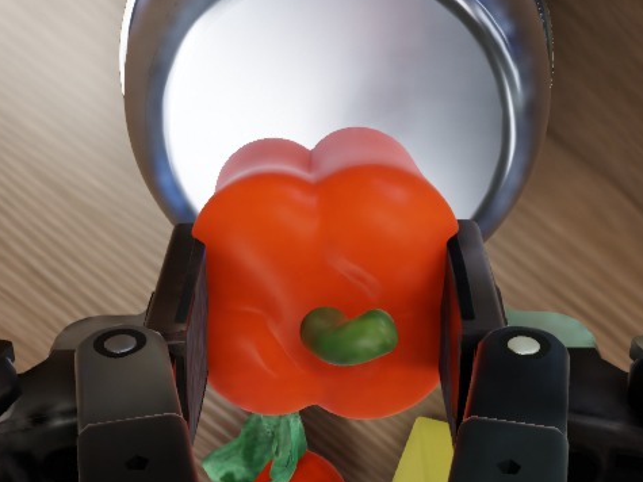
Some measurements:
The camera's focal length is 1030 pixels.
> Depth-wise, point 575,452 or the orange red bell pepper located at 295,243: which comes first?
Point 575,452.
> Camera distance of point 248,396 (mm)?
About 169 millimetres.
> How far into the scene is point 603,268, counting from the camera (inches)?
About 12.1 inches.
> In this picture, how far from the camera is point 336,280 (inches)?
About 6.3 inches.
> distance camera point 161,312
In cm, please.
About 14.5 centimetres.
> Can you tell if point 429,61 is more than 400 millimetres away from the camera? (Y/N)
N.
